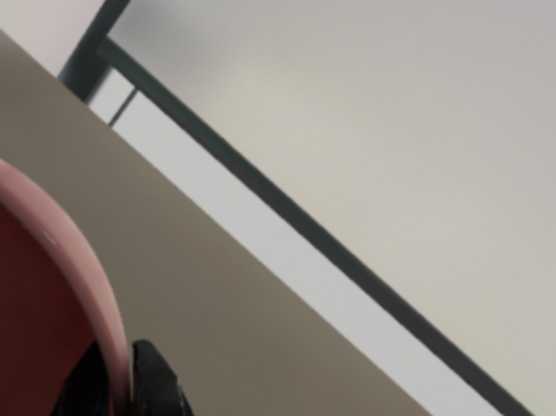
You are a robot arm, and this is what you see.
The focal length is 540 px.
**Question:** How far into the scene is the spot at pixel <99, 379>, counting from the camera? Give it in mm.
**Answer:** It's roughly 105 mm from the lens.

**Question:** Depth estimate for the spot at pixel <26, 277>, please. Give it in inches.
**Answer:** The depth is 6.0 in.

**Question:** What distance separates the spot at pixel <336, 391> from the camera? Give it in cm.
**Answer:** I'd say 61.2 cm.

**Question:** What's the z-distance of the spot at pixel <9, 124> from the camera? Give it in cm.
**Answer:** Approximately 51.1 cm.

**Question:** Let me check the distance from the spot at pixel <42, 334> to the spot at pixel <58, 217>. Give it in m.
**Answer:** Estimated: 0.067 m.

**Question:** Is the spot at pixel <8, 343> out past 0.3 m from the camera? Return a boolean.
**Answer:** False

